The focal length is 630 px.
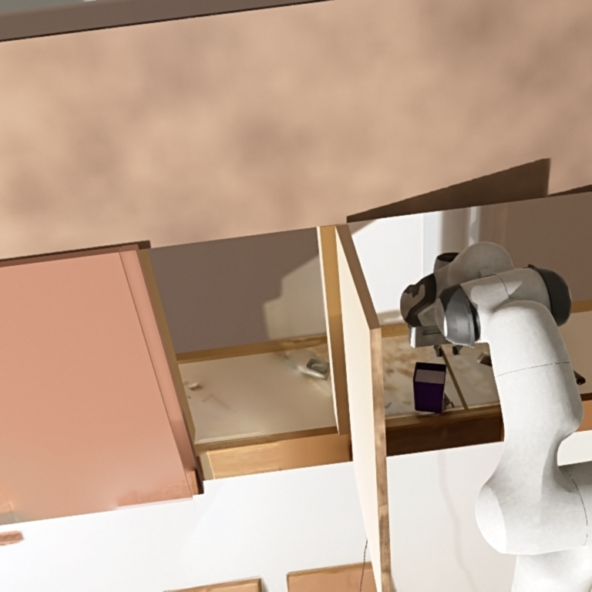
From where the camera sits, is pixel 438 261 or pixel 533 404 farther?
pixel 438 261

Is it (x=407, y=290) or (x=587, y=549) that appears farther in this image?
(x=407, y=290)

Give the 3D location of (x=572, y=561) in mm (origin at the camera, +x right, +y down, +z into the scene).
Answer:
(399, 384, 905)

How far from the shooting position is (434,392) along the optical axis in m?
1.49

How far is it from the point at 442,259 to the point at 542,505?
28.60 inches

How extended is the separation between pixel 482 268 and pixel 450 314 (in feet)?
0.41

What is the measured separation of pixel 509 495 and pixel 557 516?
64 millimetres

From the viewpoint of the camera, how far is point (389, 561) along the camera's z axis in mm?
1152

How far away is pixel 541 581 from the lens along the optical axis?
0.92 m

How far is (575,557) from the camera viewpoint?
0.90 metres

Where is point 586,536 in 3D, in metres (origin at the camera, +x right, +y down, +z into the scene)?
(0.389, 0.322, 0.839)

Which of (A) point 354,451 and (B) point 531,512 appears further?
(A) point 354,451

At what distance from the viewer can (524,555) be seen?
0.95m

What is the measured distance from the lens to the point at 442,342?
5.221 ft

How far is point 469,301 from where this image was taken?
1.00m

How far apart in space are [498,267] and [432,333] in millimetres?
518

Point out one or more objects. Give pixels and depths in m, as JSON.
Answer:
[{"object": "small grey box", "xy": [314, 369], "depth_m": 1.677}, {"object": "purple container", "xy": [428, 376], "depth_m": 1.523}]

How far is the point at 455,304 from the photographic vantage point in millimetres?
1013
